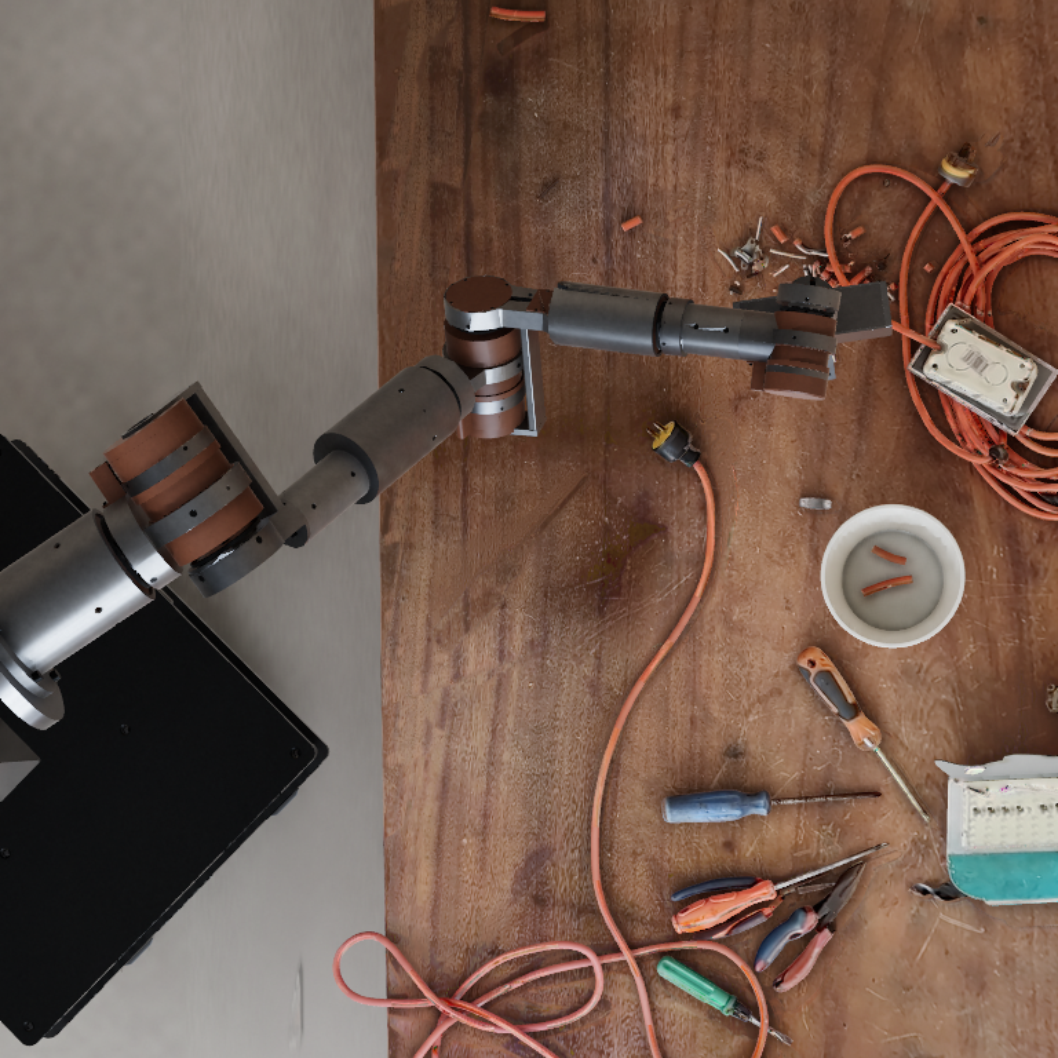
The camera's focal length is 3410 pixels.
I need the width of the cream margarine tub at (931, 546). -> 0.14 m
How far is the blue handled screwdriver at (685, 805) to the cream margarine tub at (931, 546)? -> 0.35 m
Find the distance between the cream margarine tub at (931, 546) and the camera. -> 3.33 m
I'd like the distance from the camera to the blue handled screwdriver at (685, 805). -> 3.32 m
